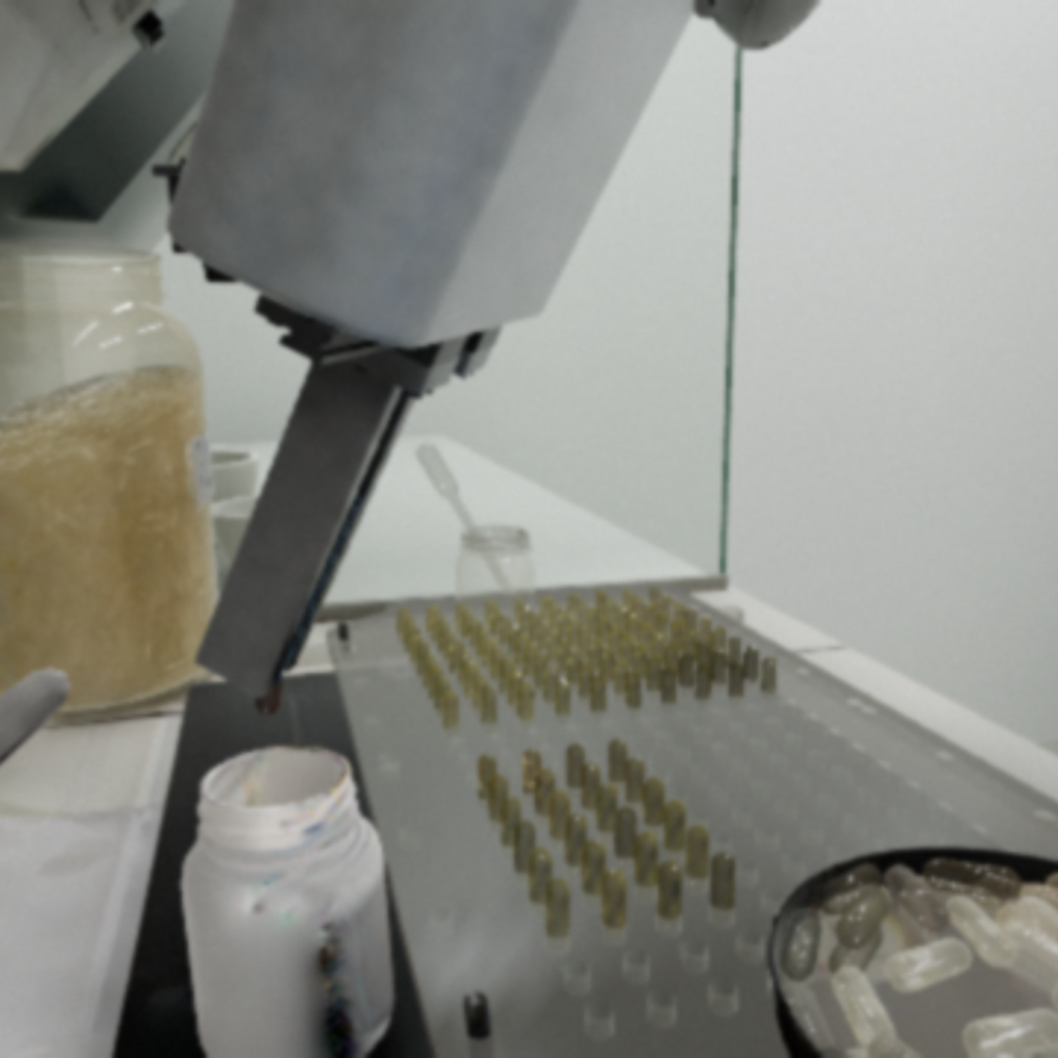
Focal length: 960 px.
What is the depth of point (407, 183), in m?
0.134
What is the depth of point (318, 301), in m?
0.138
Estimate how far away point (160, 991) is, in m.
0.282
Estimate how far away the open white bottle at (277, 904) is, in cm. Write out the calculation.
Physical size ≈ 5.1 cm
Opposite edges: (185, 912), (387, 896)
Apparent size = √((387 − 185)² + (912 − 896)²) = 203 px
Distance = focal length × physical size / apparent size = 960 × 5.1 / 203 = 24.1 cm
